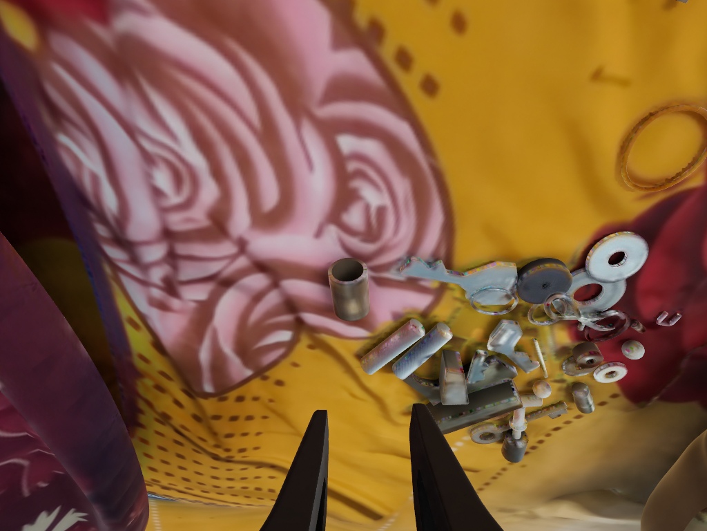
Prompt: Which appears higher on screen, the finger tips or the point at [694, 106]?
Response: In the picture, the point at [694, 106] appears higher than the finger tips.

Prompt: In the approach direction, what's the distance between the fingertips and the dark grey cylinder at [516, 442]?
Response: That'd be 65 mm.

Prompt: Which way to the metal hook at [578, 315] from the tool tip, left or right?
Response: Right, that's it.

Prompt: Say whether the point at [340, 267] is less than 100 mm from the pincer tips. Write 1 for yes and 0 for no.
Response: 1

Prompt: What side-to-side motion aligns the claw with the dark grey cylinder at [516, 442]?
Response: 88 mm right.

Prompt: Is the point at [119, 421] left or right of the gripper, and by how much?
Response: It comes to 75 mm left.

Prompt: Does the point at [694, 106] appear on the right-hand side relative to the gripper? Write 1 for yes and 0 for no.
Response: 1

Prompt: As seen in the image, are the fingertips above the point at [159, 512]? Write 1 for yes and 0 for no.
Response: 1.

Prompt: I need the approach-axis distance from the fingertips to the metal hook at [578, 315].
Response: Roughly 61 mm.

